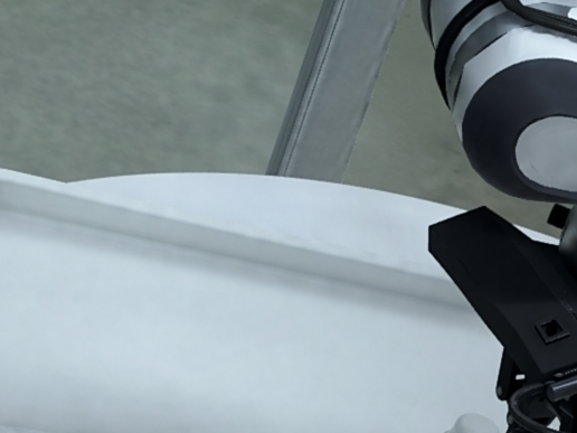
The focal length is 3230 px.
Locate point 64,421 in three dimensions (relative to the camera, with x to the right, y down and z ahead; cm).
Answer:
(-13.9, 12.7, 200.3)

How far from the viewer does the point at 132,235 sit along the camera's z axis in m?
2.188

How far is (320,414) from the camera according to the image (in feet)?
6.839

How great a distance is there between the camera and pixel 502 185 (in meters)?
1.690

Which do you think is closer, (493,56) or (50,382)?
(493,56)

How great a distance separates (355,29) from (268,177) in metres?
0.858

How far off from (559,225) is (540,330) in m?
0.097

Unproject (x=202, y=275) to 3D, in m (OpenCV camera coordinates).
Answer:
(-0.058, 0.040, 2.180)

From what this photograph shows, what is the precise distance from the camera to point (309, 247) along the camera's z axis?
86.74 inches

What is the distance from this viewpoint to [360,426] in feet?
6.844

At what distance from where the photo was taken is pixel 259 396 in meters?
2.082

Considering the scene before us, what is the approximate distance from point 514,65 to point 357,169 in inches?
85.23

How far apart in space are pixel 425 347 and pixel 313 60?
103.8cm

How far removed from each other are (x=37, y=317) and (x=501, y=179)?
49.5 centimetres

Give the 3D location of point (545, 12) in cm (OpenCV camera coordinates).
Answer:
(13.2, -10.5, 167.3)

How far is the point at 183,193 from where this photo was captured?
2270 millimetres

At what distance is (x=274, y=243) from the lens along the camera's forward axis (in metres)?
2.199

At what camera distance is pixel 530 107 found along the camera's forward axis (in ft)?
5.432

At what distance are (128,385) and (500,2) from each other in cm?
46.2
